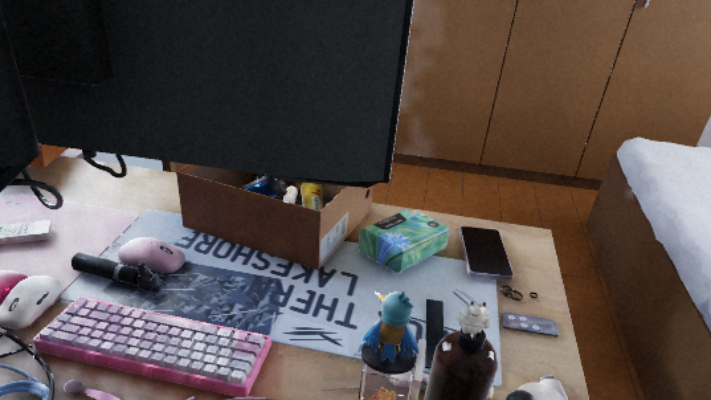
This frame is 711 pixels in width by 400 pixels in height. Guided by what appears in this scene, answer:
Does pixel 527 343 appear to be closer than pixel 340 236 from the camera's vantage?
Yes

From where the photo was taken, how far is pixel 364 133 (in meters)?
0.483

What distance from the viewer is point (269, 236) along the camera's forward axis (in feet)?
3.069

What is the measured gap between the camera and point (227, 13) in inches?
16.74

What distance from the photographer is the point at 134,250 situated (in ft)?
2.900

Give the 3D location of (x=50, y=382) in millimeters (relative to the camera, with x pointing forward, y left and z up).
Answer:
(646, 397, -237)

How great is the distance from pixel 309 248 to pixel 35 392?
45.9cm

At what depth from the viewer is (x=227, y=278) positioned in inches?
34.95

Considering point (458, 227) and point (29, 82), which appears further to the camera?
point (458, 227)

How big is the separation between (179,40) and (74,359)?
0.509m

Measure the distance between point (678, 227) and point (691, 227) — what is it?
3.5 centimetres

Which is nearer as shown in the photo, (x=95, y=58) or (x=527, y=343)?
(x=95, y=58)

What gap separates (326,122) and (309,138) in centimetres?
2.1

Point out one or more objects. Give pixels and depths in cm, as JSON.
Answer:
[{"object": "pink keyboard", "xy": [201, 358], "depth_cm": 69.6}, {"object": "green tissue pack", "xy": [392, 239], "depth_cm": 93.7}, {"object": "clear display box", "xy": [397, 395], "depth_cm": 61.1}]

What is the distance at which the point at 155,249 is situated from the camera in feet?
2.909

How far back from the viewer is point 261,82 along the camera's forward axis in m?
0.447

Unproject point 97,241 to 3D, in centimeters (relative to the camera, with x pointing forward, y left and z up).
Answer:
(94.7, 48.0, -7.8)

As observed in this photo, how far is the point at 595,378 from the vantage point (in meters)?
1.774
